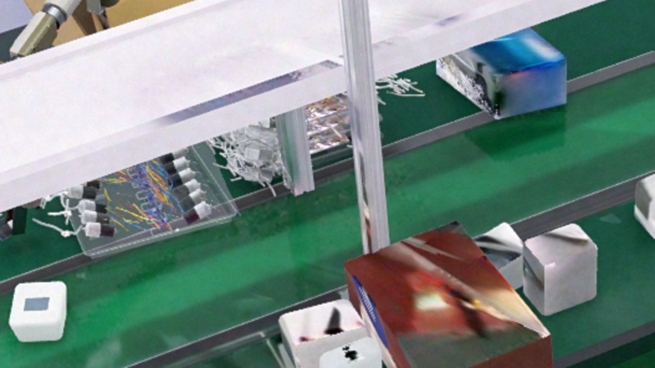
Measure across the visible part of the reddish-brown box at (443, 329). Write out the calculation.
Physical size ≈ 25.2 cm
Edges: (385, 364), (512, 288)
Apparent size = √((512 - 385)² + (364 - 288)²) = 148 px
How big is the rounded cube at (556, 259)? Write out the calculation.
Physical size ≈ 14.2 cm
Edges: (546, 232), (573, 305)
Apparent size = √((573 - 546)² + (305 - 232)²) = 78 px
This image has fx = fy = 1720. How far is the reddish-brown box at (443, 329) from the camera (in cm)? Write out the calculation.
Distance = focal length × physical size / apparent size = 1720 × 25.2 / 148 = 292.9 cm
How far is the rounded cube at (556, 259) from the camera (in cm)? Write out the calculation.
Distance = focal length × physical size / apparent size = 1720 × 14.2 / 78 = 313.1 cm
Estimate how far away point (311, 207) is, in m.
3.332
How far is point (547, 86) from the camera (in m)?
3.446
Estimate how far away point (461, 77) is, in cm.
352.1
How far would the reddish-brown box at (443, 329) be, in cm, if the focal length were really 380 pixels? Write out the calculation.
Distance = focal length × physical size / apparent size = 380 × 25.2 / 148 = 64.7 cm
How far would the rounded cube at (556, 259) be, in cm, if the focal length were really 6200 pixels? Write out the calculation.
Distance = focal length × physical size / apparent size = 6200 × 14.2 / 78 = 1128.7 cm
